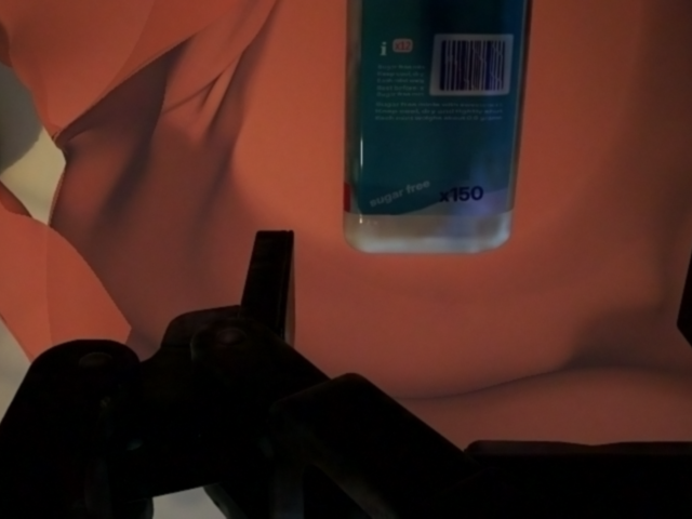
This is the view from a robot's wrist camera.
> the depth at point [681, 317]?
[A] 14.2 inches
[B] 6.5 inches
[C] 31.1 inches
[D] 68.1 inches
B
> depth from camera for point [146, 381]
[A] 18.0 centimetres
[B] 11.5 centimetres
B
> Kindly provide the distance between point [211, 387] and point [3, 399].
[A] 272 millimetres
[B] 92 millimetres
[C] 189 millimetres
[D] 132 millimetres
A
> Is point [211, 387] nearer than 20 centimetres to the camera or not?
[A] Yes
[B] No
A
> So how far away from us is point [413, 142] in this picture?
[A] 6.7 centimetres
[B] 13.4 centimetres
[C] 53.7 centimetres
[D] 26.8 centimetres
D
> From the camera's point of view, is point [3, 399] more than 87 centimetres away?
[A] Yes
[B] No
B
